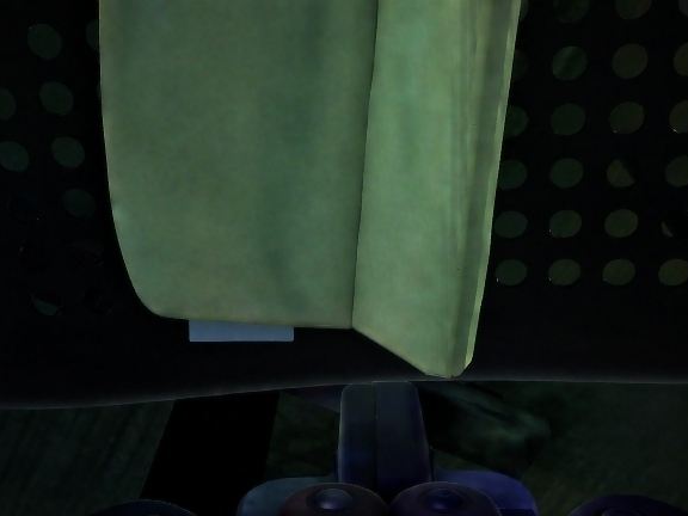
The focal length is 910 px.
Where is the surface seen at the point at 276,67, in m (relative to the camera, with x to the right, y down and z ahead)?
(-0.024, -0.069, 0.330)

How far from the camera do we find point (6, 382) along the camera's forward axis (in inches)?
16.37

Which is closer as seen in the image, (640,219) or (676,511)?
(676,511)

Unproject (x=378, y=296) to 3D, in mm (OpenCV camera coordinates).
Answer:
(13, 15, 359)

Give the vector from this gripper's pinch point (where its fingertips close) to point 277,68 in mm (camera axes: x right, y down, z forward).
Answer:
(-30, -99, 185)

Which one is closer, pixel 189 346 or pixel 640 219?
pixel 640 219

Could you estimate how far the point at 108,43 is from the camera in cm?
32.5

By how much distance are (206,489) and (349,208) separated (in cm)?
31.0

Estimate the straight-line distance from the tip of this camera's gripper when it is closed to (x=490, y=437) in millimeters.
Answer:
713

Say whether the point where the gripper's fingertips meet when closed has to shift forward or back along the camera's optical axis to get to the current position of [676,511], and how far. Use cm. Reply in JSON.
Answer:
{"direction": "back", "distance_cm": 5.1}

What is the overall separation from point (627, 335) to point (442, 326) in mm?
101

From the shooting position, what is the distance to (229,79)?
332mm

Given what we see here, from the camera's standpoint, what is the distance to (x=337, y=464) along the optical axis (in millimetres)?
120

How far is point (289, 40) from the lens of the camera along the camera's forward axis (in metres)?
0.326

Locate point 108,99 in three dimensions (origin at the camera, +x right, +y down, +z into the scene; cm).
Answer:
(-8.6, -5.8, 33.4)

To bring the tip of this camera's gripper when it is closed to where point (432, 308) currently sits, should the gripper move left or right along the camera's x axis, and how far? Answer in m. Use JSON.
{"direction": "right", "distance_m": 0.027}

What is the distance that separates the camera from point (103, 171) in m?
0.367

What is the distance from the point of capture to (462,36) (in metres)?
0.287

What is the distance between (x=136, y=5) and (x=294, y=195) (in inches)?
3.53

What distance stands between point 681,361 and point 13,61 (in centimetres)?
30.3

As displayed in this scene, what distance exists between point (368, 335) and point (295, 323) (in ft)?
0.101

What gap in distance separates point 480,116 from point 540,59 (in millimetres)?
57

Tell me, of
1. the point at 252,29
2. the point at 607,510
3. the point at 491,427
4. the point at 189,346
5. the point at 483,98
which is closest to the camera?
the point at 607,510

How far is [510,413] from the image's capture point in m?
0.833

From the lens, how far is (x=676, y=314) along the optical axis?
1.243 feet

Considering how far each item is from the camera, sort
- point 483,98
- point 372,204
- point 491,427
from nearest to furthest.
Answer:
1. point 483,98
2. point 372,204
3. point 491,427

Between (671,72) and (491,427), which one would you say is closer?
(671,72)
